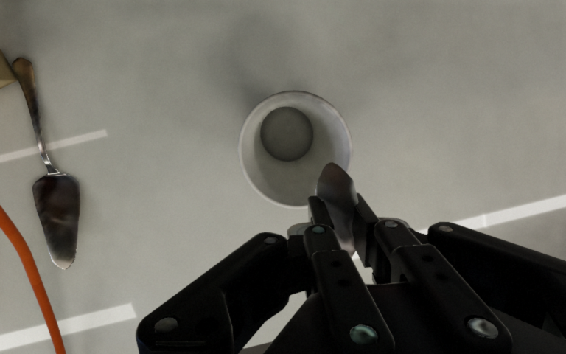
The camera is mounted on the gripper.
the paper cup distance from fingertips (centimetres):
18.9
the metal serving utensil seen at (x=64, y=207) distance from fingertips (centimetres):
31.9
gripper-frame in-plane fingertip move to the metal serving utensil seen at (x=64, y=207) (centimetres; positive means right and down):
(-25.8, 6.8)
